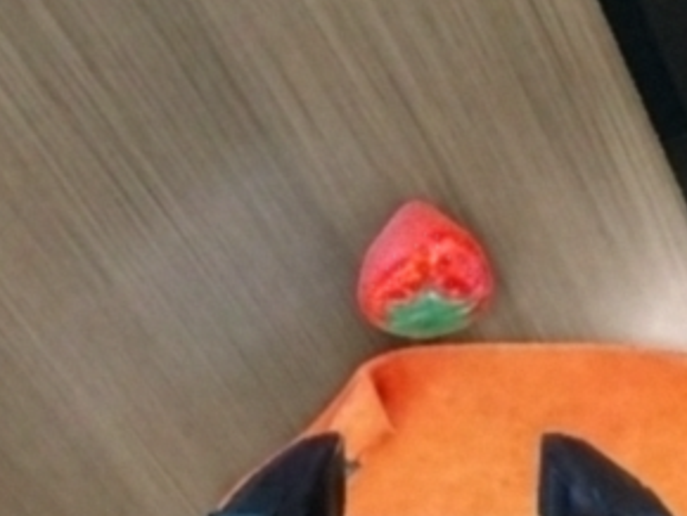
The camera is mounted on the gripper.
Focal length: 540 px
<question>How far away from the viewer does the red strawberry seen at [420, 266] sit?
[A] 15 centimetres
[B] 28 centimetres</question>
<answer>[A]</answer>
<question>Is the spot at [283, 67] at less than 30 centimetres from the camera?
[A] No
[B] Yes</question>
<answer>[B]</answer>
<question>please estimate depth for the spot at [103, 507]
[A] 42 centimetres
[B] 22 centimetres</question>
<answer>[B]</answer>
<question>Give me the depth of the spot at [460, 268].
[A] 10 centimetres
[B] 15 centimetres</question>
<answer>[B]</answer>
<question>Which is further into the scene, the spot at [524, 46] or the spot at [669, 152]?
[A] the spot at [524, 46]
[B] the spot at [669, 152]</question>
<answer>[B]</answer>
<question>Determine the distance from the spot at [200, 398] to the red strawberry seen at [420, 266].
[A] 11 centimetres
[B] 15 centimetres</question>
<answer>[A]</answer>
